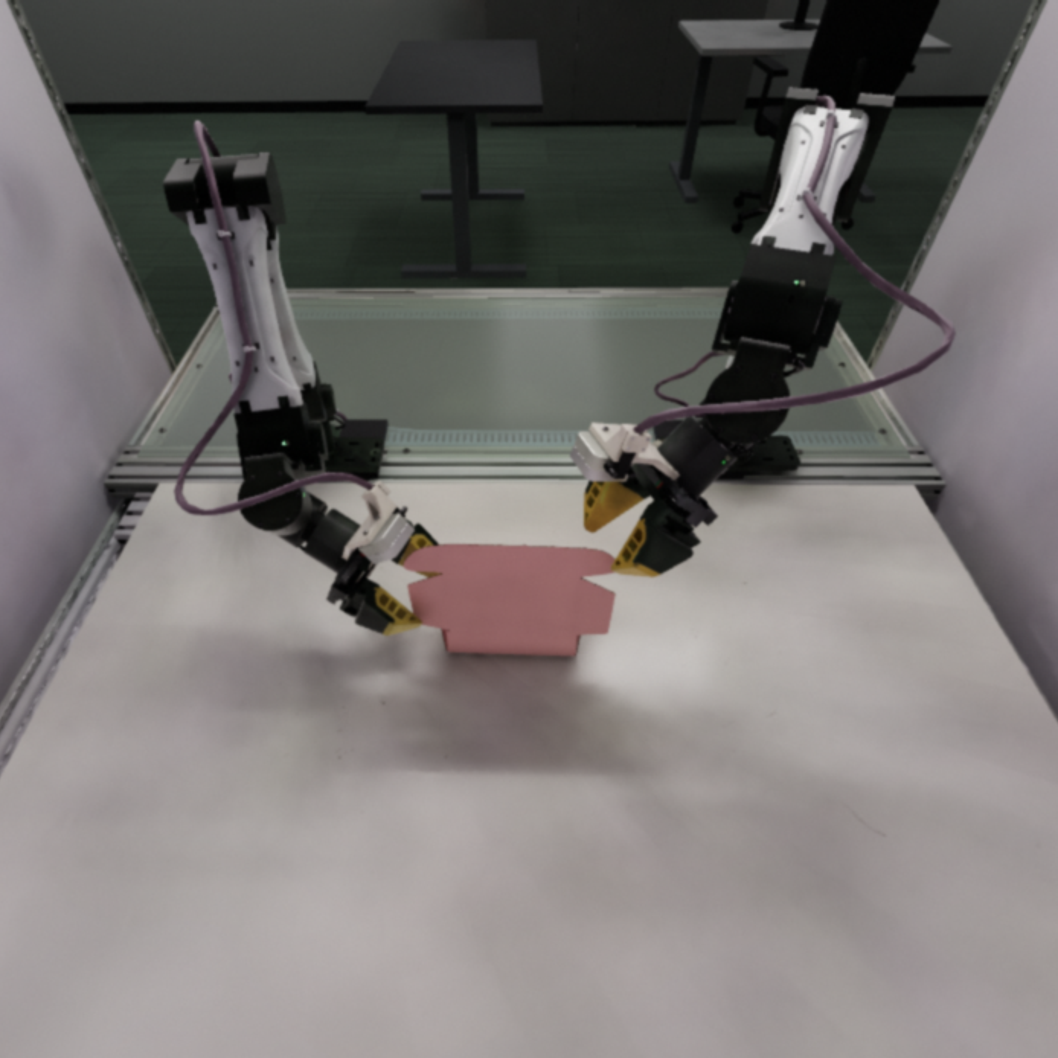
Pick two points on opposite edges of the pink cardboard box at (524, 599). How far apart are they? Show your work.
Actual size ≈ 21.2 cm
Opposite edges: (410, 599), (613, 599)
Apparent size = 613 - 410 = 203 px
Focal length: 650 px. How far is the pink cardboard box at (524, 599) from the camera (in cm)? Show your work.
Depth = focal length × actual size / apparent size = 650 × 21.2 / 203 = 67.9 cm
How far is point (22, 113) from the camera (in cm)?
80.6
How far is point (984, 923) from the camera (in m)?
0.57
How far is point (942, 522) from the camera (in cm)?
95.1
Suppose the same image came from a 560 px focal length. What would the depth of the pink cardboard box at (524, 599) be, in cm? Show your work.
Depth = focal length × actual size / apparent size = 560 × 21.2 / 203 = 58.5 cm
